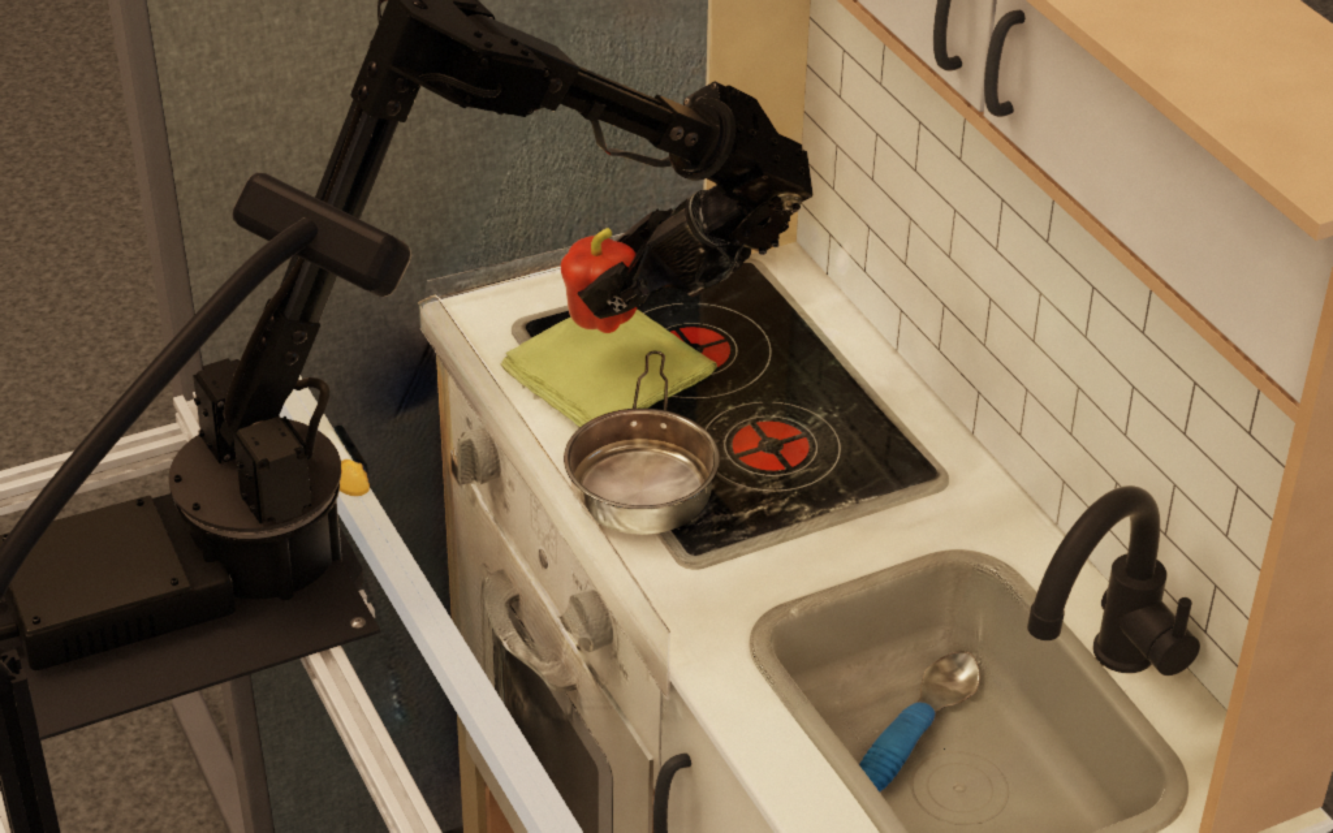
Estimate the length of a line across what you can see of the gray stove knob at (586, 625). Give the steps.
Physical size: about 3.9 cm
Edges: (571, 595), (598, 649)
Size in pixels = sqrt((598 - 571)^2 + (649 - 595)^2) = 60 px
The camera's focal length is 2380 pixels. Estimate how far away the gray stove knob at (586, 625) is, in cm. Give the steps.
Distance from the camera = focal length * physical size / size in pixels = 2380 * 3.9 / 60 = 154.7 cm
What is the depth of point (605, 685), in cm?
155.1
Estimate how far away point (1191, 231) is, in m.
1.175
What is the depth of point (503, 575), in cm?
167.8
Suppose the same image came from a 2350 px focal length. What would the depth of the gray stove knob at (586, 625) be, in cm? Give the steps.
Distance from the camera = focal length * physical size / size in pixels = 2350 * 3.9 / 60 = 152.8 cm
